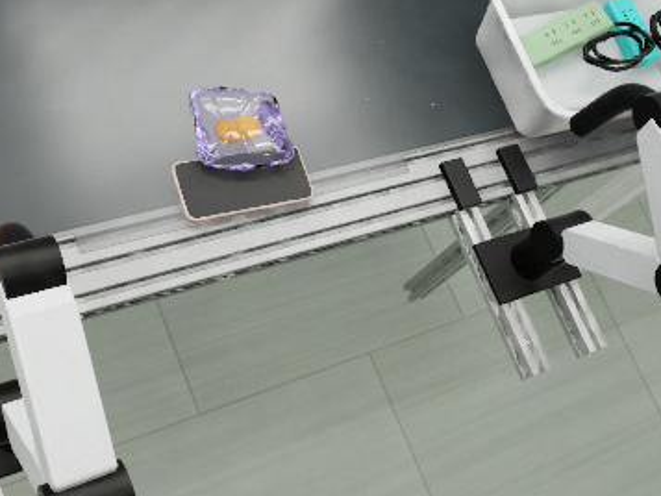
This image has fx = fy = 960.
* **nearer item, the point at x=245, y=224 vs the point at x=56, y=272:** the point at x=56, y=272
* **the snack located at x=236, y=134 camera depth:** 42.0 in
* **sensor-to-point at x=267, y=186 distance:** 42.6 in
* **range to the phone located at x=195, y=193:** 41.3 in
* **closest to lens, the point at x=511, y=63 or the point at x=163, y=276:** the point at x=163, y=276
* **distance camera to the point at x=50, y=248:** 25.8 in
* **the point at x=58, y=326 distance from lens:** 25.7 in
